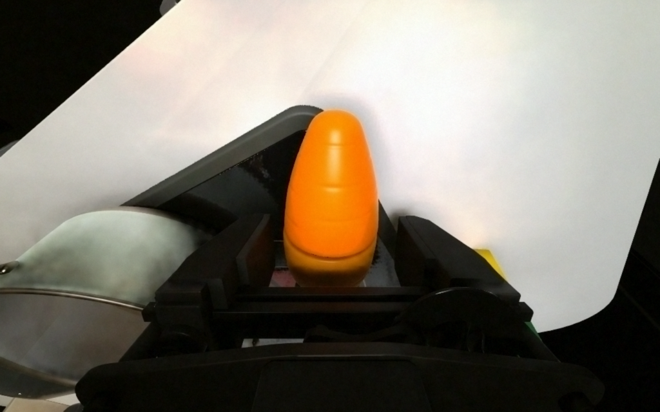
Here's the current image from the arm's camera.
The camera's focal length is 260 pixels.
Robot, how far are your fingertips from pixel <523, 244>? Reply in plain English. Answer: Distance from the claw tips to pixel <523, 244> is estimated at 11 cm.
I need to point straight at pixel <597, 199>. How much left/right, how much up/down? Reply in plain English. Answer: The lateral and vertical move bringing the gripper in line with pixel <597, 199> is 12 cm right and 1 cm up.
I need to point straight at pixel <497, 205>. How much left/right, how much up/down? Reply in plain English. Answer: The in-plane displacement between the gripper axis and pixel <497, 205> amounts to 8 cm right and 1 cm up.
